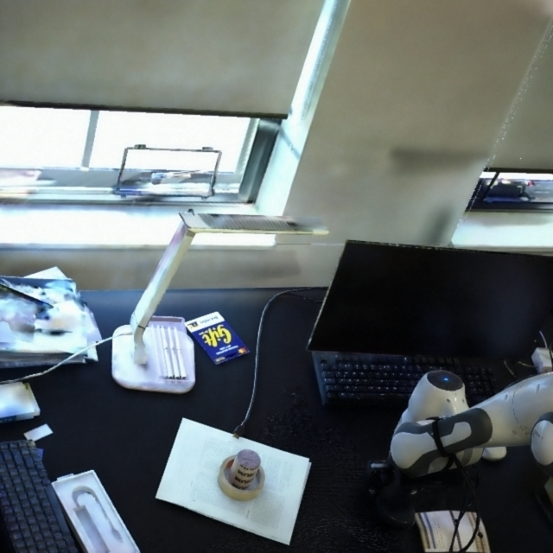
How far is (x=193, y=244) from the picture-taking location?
2.910 meters

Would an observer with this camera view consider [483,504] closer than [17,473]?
No

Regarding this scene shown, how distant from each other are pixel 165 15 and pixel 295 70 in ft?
1.119

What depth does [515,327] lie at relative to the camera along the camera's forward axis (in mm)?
2762

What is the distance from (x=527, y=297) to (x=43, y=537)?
1167 millimetres

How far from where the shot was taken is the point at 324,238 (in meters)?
3.036

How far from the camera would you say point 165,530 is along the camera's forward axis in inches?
93.34

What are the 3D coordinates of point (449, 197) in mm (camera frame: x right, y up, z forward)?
(431, 196, 3045)

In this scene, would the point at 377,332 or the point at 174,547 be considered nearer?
the point at 174,547

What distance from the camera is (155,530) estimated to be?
7.759 feet

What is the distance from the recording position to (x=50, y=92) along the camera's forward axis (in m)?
2.595

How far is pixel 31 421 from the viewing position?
2.478 meters

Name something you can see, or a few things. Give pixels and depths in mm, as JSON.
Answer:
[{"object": "white desk lamp", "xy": [138, 356], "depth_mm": 2628}, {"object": "white papers", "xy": [276, 508], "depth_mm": 2468}, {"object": "black computer monitor", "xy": [390, 304], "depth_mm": 2633}]

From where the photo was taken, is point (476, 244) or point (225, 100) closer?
point (225, 100)

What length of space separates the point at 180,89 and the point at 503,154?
877 mm

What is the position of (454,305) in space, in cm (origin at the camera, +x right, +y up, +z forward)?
(39.0, -6.3, 267.6)

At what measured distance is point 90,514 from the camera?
2334 millimetres

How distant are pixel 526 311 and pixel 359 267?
44.4cm
